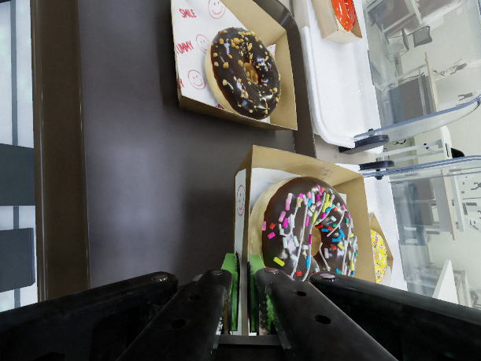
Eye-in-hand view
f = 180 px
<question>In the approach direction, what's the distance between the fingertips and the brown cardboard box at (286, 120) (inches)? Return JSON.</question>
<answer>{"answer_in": 3.7}</answer>
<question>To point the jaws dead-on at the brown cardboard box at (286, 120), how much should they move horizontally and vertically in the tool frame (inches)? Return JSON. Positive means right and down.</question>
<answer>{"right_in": 2.3, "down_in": -6.0}</answer>
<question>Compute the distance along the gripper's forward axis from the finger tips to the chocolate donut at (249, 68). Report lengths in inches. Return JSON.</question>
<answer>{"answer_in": 2.4}</answer>
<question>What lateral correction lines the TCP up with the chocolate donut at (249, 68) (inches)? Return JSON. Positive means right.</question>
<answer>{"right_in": 0.4}</answer>
